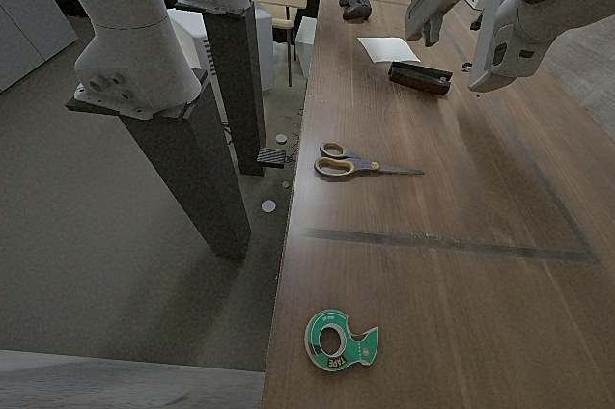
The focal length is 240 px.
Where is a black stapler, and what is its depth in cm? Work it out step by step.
Location: (416, 81)
Edges: (388, 72), (450, 84)
Size in the image = sqrt((450 - 388)^2 + (84 - 72)^2) = 63 px
Real size: about 15.4 cm
Distance = focal length * real size / size in the image = 240 * 15.4 / 63 = 58.7 cm
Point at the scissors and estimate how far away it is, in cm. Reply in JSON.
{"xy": [361, 164], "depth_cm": 42.6}
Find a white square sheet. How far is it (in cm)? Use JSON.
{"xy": [397, 51], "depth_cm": 72.3}
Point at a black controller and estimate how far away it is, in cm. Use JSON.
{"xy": [357, 2], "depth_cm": 81.6}
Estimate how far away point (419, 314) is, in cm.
30.1
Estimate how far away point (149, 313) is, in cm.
99.1
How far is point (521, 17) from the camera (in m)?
0.349
